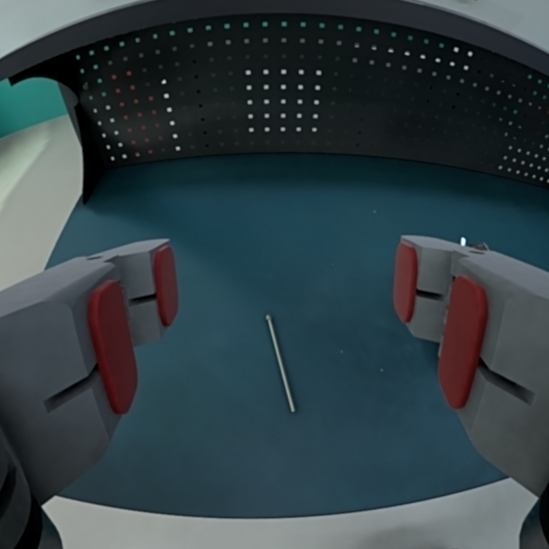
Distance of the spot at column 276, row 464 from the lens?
36.3 cm, roughly.

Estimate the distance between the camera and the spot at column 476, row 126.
Depth: 67.3 cm.

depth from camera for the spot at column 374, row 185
Depth: 70.6 cm.

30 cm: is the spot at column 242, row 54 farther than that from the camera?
yes

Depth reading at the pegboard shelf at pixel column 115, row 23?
It's about 33.0 cm away.

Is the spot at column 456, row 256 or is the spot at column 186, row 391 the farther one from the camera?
The more distant is the spot at column 186, row 391.

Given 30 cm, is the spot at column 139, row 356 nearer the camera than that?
no

